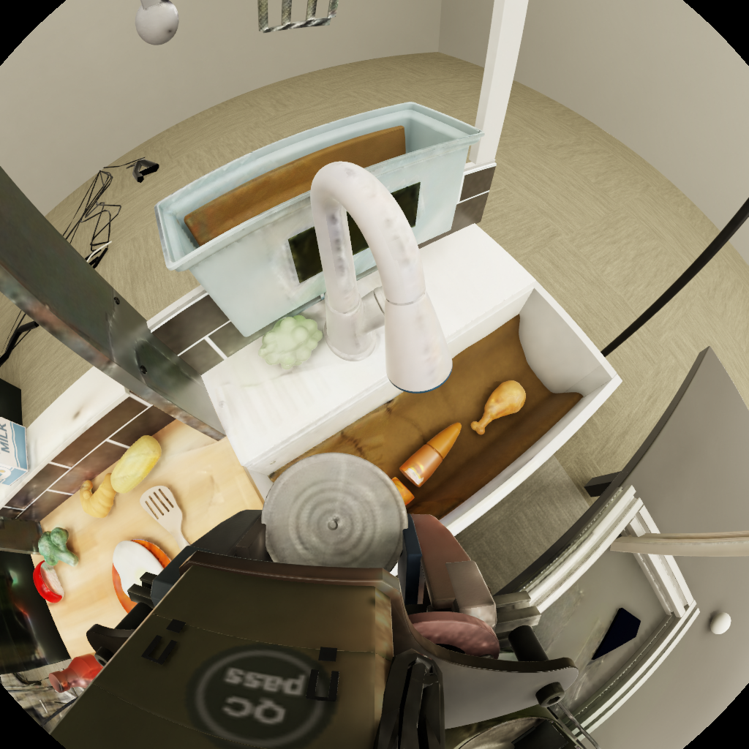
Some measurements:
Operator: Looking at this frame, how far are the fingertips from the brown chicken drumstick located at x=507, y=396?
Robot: roughly 36.0 cm
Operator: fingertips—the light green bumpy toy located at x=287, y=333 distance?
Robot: roughly 21.7 cm
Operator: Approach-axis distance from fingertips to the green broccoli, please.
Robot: roughly 11.0 cm
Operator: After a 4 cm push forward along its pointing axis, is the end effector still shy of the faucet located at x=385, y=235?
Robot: no
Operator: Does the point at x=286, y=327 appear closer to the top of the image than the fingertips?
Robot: yes
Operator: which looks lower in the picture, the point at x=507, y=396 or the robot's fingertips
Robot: the robot's fingertips
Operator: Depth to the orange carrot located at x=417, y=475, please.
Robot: roughly 37.1 cm
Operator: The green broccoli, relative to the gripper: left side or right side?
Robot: left
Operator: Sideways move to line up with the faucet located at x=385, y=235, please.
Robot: right 1.6 cm
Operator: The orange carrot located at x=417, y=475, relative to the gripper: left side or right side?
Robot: right
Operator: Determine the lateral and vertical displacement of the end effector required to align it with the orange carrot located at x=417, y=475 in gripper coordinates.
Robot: right 6.1 cm and down 7.4 cm
